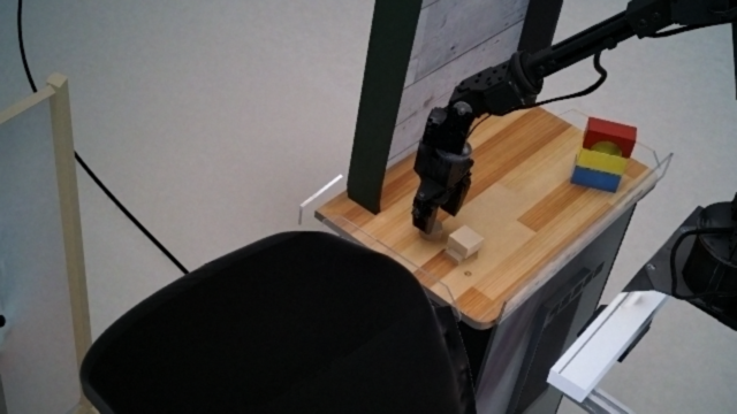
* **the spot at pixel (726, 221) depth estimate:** 44.5 inches.
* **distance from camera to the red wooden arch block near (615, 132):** 51.2 inches.
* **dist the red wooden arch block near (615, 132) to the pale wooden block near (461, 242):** 10.0 inches.
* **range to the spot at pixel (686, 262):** 45.5 inches.
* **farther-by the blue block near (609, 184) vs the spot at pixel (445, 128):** 9.1 inches.
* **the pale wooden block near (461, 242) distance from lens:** 47.6 inches.
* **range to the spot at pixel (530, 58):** 42.0 inches.
